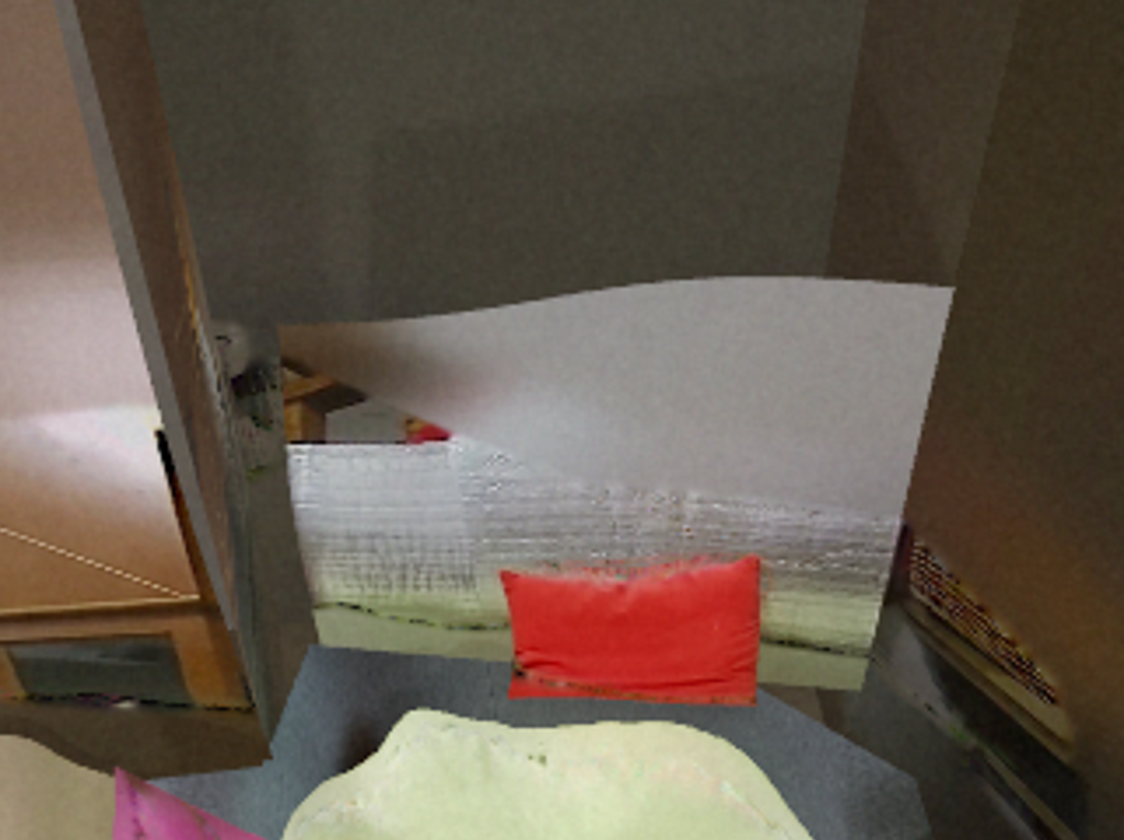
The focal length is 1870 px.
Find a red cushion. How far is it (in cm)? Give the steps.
Location: (702, 624)
Opposite edges: (512, 630), (758, 630)
Apparent size = 758 - 512 = 246 px
Actual size: about 41.4 cm
Depth = focal length * actual size / apparent size = 1870 * 41.4 / 246 = 314.7 cm
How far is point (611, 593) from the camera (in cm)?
310.0
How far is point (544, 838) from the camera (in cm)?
298.2
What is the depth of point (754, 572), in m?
3.079
